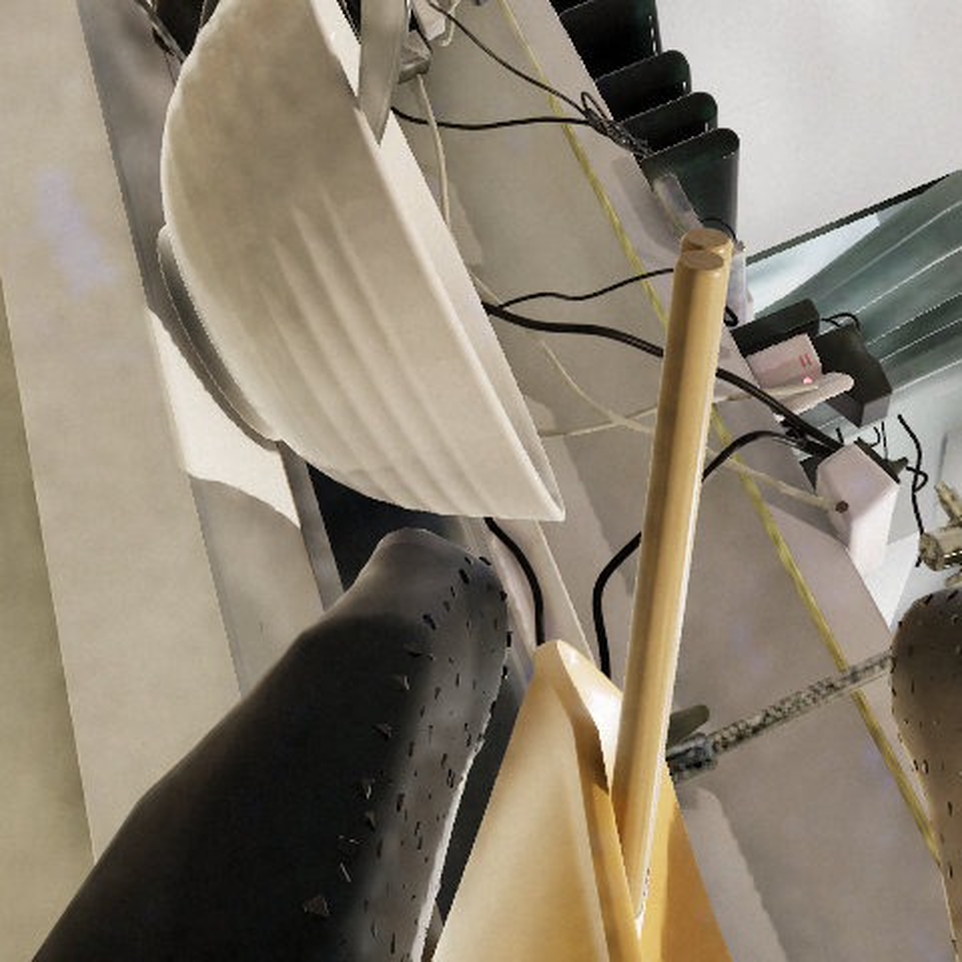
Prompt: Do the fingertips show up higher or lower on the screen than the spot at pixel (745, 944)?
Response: Higher

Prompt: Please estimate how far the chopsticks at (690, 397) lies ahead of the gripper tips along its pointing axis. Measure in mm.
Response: Approximately 11 mm

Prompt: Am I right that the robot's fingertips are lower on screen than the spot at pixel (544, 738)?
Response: No

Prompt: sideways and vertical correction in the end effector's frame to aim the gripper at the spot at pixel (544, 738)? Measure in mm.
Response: 22 mm to the left, then 60 mm down

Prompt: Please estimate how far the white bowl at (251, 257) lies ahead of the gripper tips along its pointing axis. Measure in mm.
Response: Approximately 130 mm

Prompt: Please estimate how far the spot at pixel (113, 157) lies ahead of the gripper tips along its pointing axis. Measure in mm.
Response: Approximately 182 mm

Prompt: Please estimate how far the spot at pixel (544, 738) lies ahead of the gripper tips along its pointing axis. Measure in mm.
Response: Approximately 44 mm

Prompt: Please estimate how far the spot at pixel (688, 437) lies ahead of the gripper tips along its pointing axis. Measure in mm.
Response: Approximately 12 mm

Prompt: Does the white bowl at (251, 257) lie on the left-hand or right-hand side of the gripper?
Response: Left

